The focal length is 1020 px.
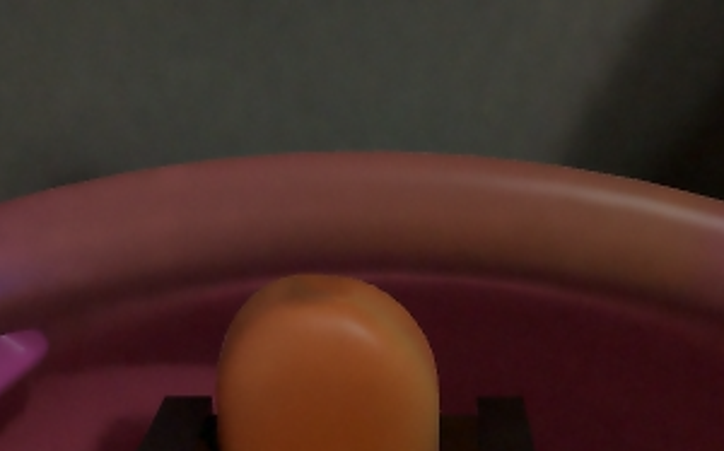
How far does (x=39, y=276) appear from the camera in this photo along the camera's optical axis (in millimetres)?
93

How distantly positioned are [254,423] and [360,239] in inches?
0.95

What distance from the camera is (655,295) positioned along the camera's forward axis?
0.09 metres

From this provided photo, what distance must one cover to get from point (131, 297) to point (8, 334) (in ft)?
0.04

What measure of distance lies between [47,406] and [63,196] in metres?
0.07

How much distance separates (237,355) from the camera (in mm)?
70

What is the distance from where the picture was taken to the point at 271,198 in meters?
0.09

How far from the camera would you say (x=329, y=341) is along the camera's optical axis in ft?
0.22

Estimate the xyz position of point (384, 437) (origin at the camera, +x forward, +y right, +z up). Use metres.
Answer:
(0.071, 0.002, -0.015)

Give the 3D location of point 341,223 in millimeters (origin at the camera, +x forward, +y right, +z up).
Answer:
(90, -2, 0)

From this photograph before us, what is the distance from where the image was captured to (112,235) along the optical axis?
0.09m

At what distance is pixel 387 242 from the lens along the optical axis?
0.09m

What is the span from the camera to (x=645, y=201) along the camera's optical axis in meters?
0.09

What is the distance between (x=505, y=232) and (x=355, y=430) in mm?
26

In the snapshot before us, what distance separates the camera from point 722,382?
138 mm

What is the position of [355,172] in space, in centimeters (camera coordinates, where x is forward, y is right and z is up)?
(8.9, 0.0, 0.5)
